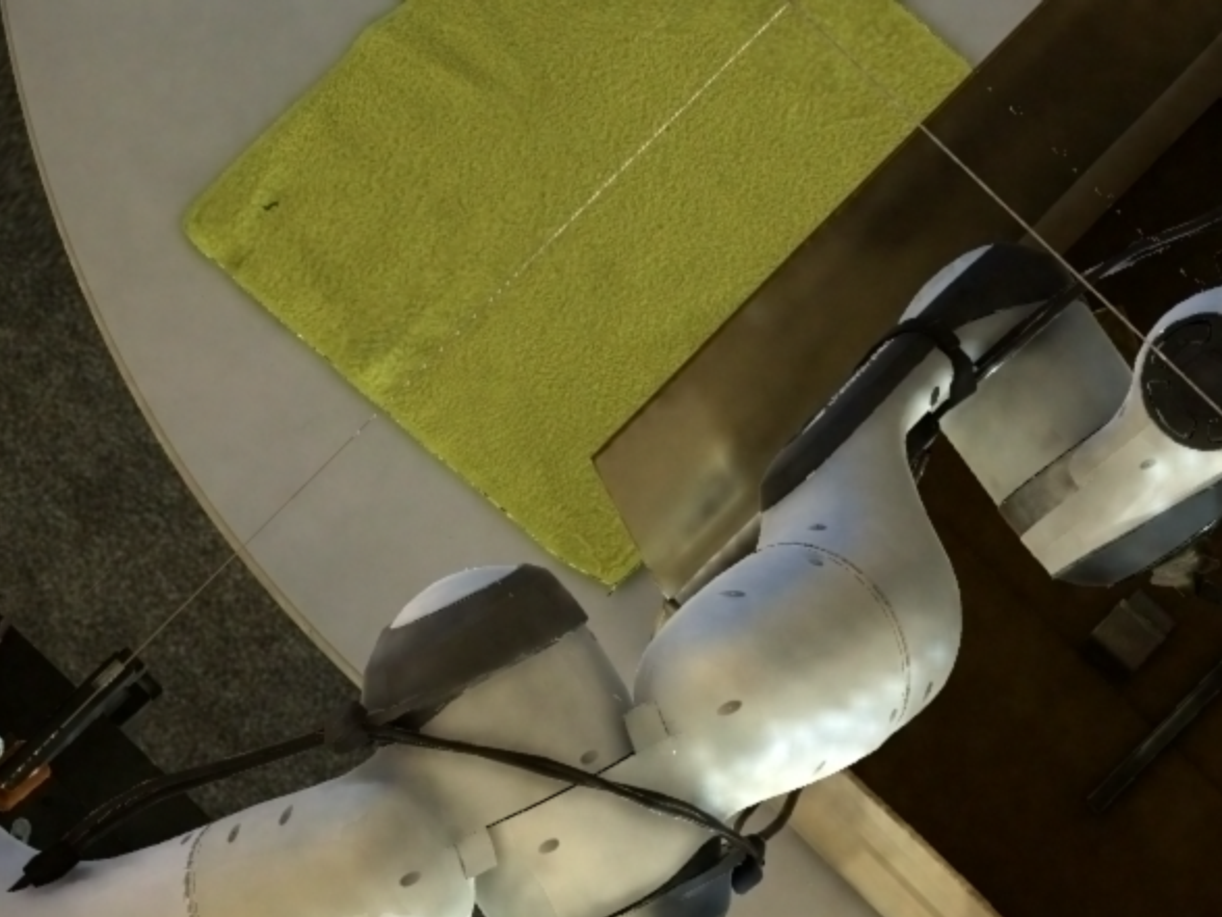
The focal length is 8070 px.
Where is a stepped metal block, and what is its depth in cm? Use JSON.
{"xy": [1141, 614], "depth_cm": 445.8}
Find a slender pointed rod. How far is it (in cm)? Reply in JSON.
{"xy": [1183, 716], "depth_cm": 444.0}
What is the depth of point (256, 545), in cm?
444.9
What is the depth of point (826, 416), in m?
3.934
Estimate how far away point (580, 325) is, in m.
4.475
